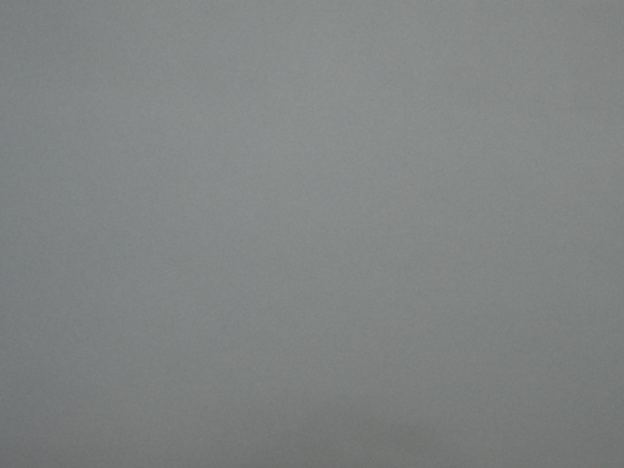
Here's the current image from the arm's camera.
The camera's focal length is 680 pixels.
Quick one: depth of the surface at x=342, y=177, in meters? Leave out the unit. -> 0.137
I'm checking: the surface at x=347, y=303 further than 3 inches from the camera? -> yes
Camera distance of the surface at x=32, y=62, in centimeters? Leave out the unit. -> 13.6
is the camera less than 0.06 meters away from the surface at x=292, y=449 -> no
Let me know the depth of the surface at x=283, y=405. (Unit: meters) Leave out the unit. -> 0.142
